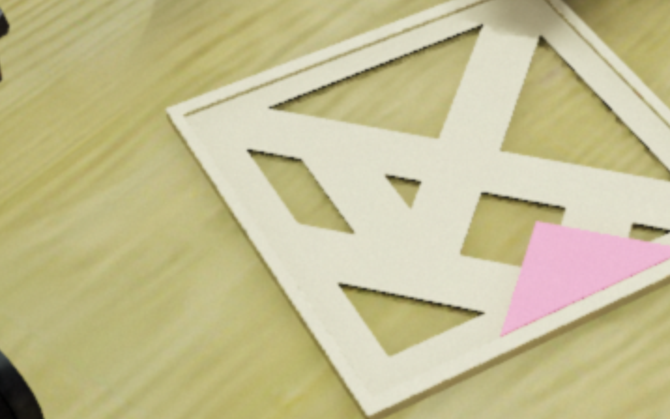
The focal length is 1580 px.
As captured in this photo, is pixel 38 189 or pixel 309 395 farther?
pixel 38 189

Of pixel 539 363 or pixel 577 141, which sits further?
pixel 577 141

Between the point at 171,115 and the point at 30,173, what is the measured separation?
0.147 ft

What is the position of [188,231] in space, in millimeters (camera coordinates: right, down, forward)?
(-42, 6, 453)

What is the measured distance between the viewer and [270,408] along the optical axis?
16.10 inches

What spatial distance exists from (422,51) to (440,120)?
0.03 meters

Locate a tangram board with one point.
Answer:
[502,58]

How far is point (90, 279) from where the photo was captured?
443 millimetres

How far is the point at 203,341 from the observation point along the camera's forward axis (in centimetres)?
42.6

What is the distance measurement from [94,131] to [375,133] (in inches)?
3.37

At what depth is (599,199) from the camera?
1.471ft

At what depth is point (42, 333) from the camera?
0.43 m

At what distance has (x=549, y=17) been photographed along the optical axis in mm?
504

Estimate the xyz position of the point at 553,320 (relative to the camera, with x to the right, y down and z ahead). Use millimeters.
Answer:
(58, 30, 417)

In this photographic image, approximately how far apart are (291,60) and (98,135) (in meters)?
0.07

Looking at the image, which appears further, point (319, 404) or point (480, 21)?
point (480, 21)

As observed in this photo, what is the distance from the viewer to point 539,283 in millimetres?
426

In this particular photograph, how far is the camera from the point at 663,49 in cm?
49.4

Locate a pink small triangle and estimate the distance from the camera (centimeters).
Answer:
(551, 266), 42.9 centimeters
